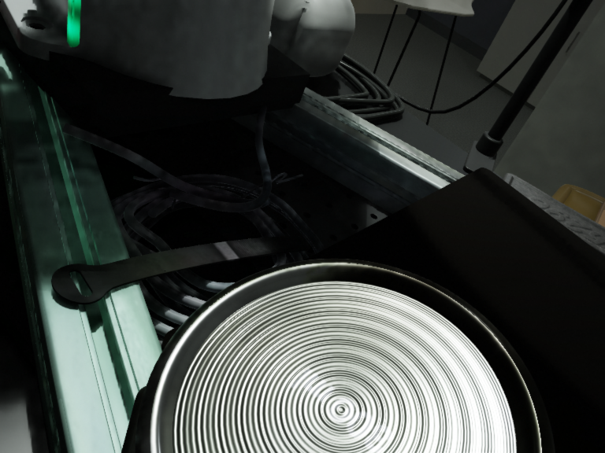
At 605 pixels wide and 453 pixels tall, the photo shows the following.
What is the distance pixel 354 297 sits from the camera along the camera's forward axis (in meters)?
0.092

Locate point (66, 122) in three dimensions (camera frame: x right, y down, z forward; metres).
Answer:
(-0.129, -0.057, 0.295)

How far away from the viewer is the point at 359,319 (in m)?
0.088

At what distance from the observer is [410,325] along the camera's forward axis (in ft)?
0.286

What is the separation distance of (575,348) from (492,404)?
23.9cm

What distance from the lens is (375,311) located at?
0.294ft

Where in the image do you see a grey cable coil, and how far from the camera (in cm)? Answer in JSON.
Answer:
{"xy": [173, 196], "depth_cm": 29.5}

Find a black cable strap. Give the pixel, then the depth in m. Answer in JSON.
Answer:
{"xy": [62, 279], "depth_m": 0.210}

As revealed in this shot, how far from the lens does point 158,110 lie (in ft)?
1.033

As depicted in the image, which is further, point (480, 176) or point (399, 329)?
point (480, 176)

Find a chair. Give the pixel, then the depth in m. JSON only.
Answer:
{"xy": [442, 9], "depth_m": 1.876}

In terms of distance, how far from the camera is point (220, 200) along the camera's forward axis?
0.298 meters

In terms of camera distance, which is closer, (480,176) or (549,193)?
(480,176)

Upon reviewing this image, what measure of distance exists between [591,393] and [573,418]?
0.025 m

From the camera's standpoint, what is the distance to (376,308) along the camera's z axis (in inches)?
3.54

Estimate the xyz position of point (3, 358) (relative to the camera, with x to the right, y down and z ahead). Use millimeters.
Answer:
(-131, 58, 235)

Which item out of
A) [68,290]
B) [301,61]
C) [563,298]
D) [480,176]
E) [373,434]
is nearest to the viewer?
[373,434]

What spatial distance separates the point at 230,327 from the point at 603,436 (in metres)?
0.228

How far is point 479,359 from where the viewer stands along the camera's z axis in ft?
0.269

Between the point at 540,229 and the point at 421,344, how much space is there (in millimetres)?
317
